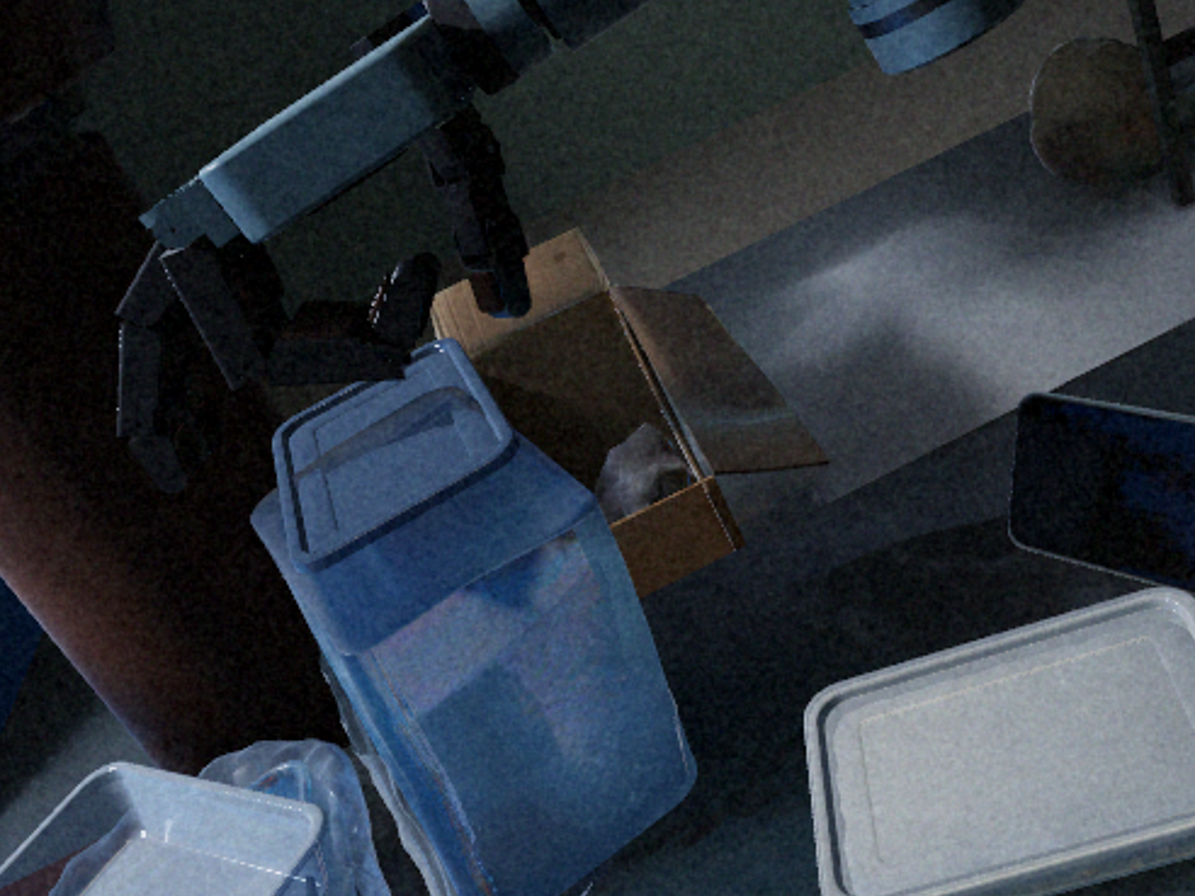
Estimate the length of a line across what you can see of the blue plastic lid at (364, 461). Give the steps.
Real size: about 10.2 cm
Edges: (282, 508), (488, 391)
Size in pixels = sqrt((488 - 282)^2 + (508 - 391)^2) = 237 px
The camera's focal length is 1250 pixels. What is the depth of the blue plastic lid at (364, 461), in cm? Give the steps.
Depth = focal length * real size / size in pixels = 1250 * 10.2 / 237 = 53.8 cm
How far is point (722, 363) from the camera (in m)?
1.37
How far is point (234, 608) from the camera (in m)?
0.63
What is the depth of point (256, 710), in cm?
64.7
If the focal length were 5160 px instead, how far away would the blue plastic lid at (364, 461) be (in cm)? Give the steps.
Depth = focal length * real size / size in pixels = 5160 * 10.2 / 237 = 222.1 cm
